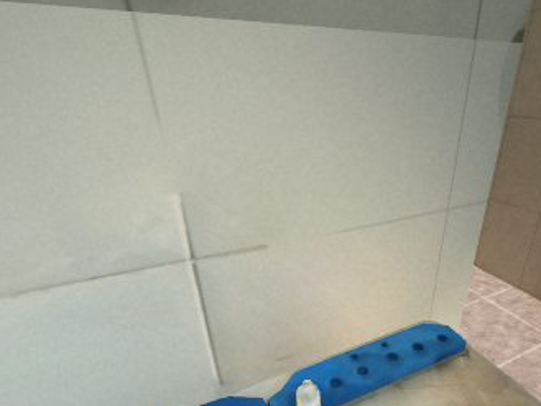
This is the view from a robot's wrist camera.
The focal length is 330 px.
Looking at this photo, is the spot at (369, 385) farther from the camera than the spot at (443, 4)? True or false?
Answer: false
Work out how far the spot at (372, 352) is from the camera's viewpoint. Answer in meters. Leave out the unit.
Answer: 0.30
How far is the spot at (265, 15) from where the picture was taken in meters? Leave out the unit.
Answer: 0.30
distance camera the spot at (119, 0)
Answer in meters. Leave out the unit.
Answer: 0.28
